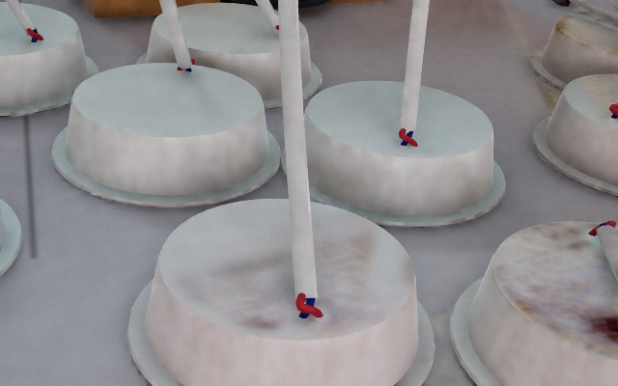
Prompt: What depth does the camera see the spot at 154,60 at?
Response: 13.6 inches

Prompt: hey which is further back, the spot at 180,136 or the housing @ 294,315
Response: the spot at 180,136

Prompt: The spot at 218,364 — depth?
Response: 7.6 inches

